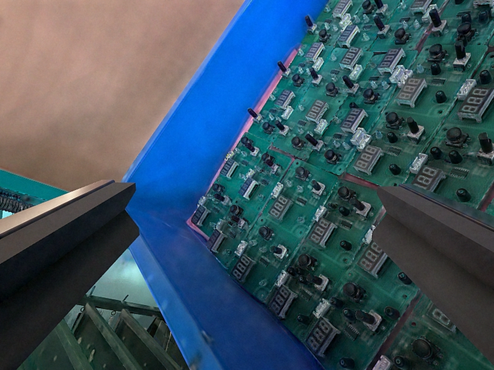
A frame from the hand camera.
Straight-line range from the fingertips to the circuit panel near column 328, row 88: 0.24 metres.
Only counting the approach direction, the surface at column 441, row 142 is forward of the fingertip plane by 0.12 metres.
In the end effector's own frame, reaching the surface at column 411, row 97 takes a move of 0.13 metres right, 0.05 metres up and 0.15 metres forward.
In the gripper's forward direction, the gap from the tips to the surface at column 265, row 12 measures 0.28 metres.
